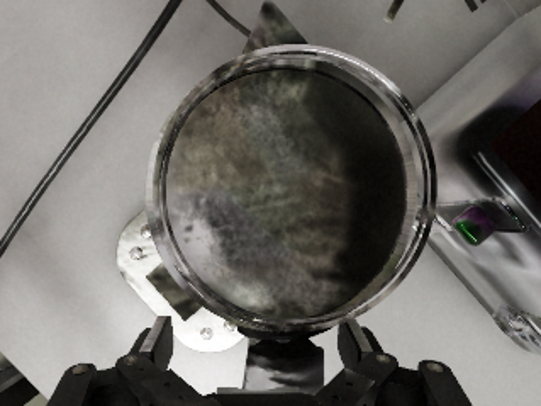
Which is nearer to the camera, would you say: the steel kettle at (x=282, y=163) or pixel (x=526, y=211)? Of the steel kettle at (x=282, y=163) and pixel (x=526, y=211), the lower depth value goes to the steel kettle at (x=282, y=163).
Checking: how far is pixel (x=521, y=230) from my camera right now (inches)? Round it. The range from the camera to pixel (x=521, y=230) is 10in.
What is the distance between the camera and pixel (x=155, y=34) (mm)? The z-distance from the camera to pixel (x=155, y=34) is 340mm.
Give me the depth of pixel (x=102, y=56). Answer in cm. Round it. Pixel (x=102, y=56) has a depth from the camera of 41cm.
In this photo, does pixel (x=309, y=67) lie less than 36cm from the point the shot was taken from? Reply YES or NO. YES.
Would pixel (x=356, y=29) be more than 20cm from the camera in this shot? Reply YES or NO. YES.
